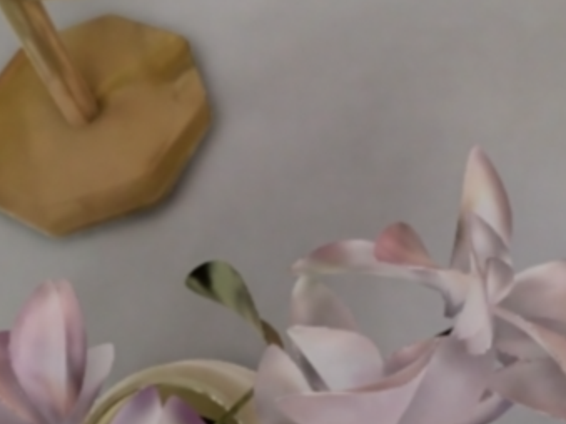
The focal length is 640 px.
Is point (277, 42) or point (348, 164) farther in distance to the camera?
point (277, 42)

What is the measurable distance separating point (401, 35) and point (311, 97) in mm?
70

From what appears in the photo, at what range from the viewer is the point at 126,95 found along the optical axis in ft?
1.299

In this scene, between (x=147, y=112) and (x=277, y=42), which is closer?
(x=147, y=112)

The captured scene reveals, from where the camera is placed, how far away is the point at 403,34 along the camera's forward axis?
1.353 ft

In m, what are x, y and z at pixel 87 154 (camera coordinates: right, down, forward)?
(-0.120, -0.035, 0.379)

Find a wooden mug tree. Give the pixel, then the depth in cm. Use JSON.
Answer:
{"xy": [89, 141], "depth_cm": 38.3}

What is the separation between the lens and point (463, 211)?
16.0 centimetres

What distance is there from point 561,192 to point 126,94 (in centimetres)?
24.8

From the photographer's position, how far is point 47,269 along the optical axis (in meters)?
0.358

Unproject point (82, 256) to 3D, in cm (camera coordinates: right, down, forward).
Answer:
(-11.6, 2.6, 36.1)

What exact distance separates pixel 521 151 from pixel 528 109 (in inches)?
1.08

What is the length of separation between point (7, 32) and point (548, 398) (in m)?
0.421

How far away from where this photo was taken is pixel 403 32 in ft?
1.355

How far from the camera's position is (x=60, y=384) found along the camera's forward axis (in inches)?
6.13

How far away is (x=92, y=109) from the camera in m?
0.383

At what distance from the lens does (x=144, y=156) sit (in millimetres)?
376
